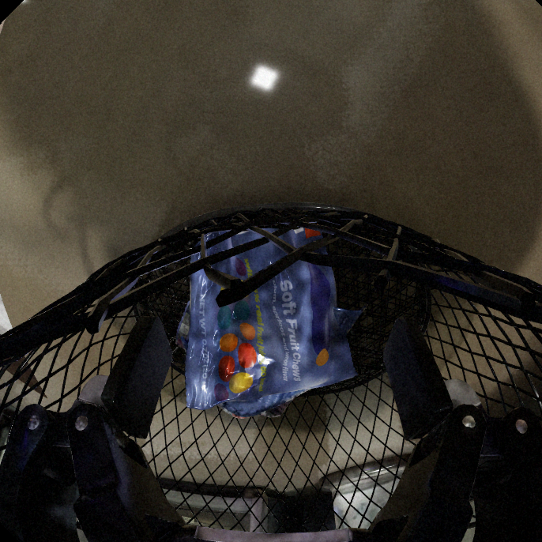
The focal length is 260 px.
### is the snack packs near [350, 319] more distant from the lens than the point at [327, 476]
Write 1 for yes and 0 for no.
0

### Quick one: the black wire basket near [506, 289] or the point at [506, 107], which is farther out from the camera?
point at [506, 107]

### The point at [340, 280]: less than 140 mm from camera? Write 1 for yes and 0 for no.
1

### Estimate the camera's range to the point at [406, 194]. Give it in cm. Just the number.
8.5

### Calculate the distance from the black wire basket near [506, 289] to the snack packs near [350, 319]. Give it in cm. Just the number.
8.4

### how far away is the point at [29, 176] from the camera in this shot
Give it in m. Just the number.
0.082

